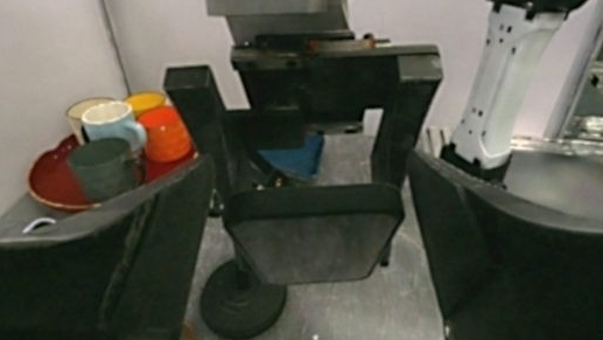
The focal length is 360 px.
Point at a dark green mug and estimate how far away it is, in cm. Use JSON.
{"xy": [91, 164], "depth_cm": 63.3}
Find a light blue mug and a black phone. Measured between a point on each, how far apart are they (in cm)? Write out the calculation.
Light blue mug: at (93, 118), depth ≈ 67.9 cm
Black phone: at (314, 242), depth ≈ 17.0 cm
Offset in the image plane ≈ 42.9 cm
Depth offset = 67.9 − 17.0 = 50.9 cm
Total distance = √(offset in the image plane² + depth offset²) = √(42.9² + 50.9²) = 66.6 cm
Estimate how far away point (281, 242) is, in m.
0.167
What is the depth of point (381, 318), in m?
0.447
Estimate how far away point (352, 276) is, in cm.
24.7
